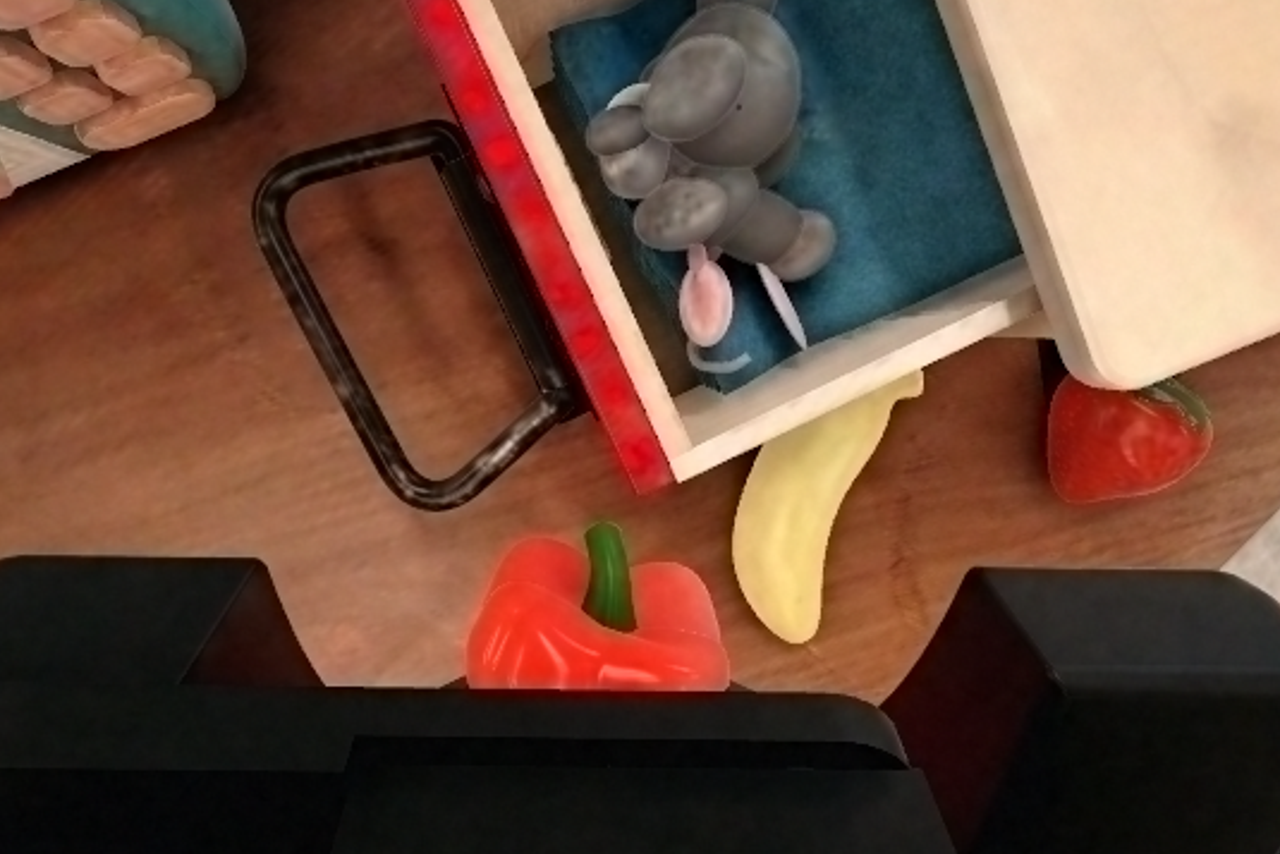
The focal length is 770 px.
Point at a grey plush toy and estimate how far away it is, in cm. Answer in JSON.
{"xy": [730, 99], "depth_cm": 15.9}
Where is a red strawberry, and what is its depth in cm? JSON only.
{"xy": [1142, 438], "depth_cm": 21.4}
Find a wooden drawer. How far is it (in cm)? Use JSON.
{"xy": [544, 285], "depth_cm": 15.8}
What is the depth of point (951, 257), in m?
0.192
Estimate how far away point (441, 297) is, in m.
0.243
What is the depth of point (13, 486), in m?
0.246
